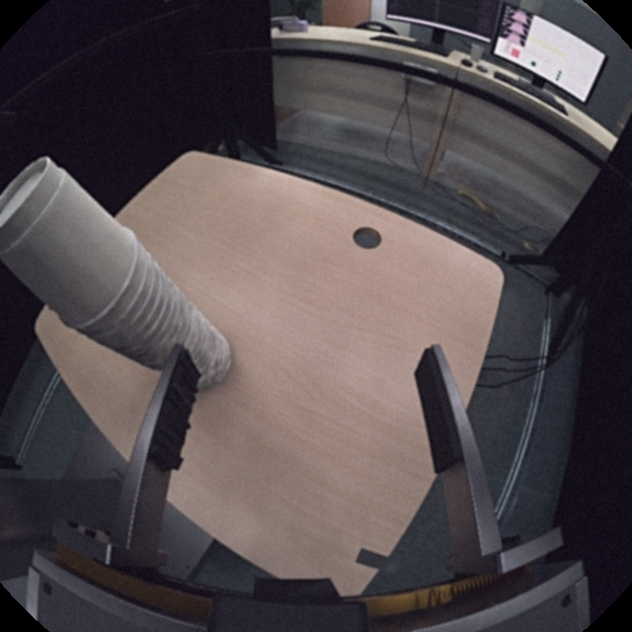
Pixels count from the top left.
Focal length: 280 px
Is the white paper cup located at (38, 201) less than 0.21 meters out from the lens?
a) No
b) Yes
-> b) Yes
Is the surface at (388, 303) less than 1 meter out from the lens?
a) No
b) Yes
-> b) Yes
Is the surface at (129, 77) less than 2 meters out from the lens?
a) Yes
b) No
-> a) Yes
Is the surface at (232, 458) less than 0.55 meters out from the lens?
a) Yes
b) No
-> a) Yes
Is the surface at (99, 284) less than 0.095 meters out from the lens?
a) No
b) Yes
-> a) No
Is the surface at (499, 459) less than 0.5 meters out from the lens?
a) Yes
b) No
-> b) No
